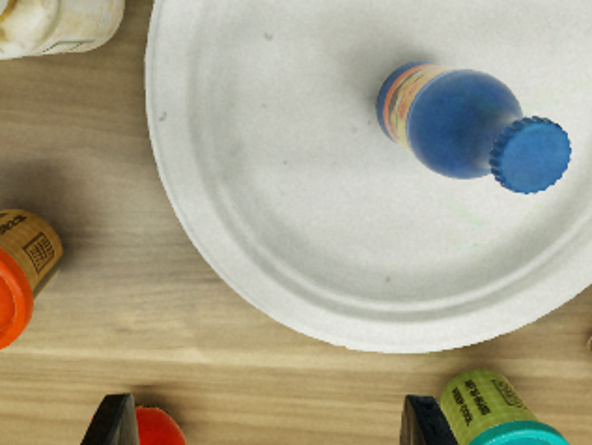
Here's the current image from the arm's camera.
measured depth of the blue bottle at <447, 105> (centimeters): 15.5
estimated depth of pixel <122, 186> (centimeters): 23.5
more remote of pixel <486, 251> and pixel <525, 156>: pixel <486, 251>
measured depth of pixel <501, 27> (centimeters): 22.0
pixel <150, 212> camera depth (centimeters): 23.9
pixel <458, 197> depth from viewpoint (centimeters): 24.1
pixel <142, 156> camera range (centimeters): 23.1
